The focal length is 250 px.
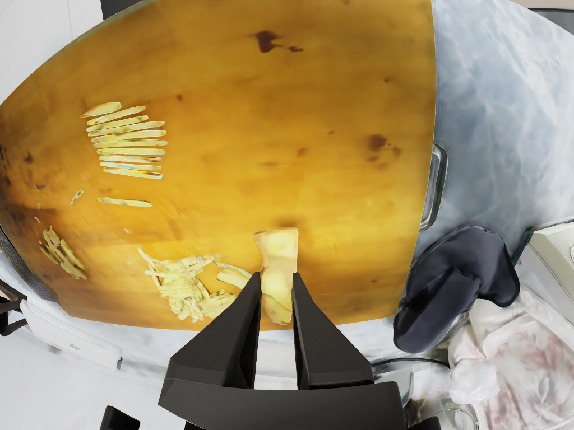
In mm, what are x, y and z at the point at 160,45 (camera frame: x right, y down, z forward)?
(-82, -110, 122)

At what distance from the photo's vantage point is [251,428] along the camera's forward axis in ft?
0.163

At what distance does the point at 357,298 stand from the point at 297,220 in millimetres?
127

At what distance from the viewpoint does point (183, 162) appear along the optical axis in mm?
170

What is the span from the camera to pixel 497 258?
22.2 cm

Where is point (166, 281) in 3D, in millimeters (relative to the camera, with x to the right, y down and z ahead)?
(-126, 70, 236)

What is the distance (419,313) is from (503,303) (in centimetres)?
14.0

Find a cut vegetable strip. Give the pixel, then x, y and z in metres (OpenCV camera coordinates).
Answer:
(129,171), at (-0.124, -0.034, 0.170)

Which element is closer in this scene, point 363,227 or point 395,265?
point 363,227

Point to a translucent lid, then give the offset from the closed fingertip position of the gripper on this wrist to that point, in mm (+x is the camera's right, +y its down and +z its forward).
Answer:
(55,332), offset (-337, 137, 91)

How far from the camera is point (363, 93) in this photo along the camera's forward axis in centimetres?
14.4

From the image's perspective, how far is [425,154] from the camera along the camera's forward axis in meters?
0.166

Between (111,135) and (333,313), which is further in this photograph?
(333,313)

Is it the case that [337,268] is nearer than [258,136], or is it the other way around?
[258,136]

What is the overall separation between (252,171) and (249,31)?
95 millimetres

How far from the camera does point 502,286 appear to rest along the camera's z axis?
23.5 cm

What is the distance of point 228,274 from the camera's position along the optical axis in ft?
0.745

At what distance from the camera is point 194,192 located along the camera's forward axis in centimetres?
18.5

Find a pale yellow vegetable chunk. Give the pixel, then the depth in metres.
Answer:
(277, 265), 0.128 metres

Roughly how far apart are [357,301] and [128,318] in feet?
1.057
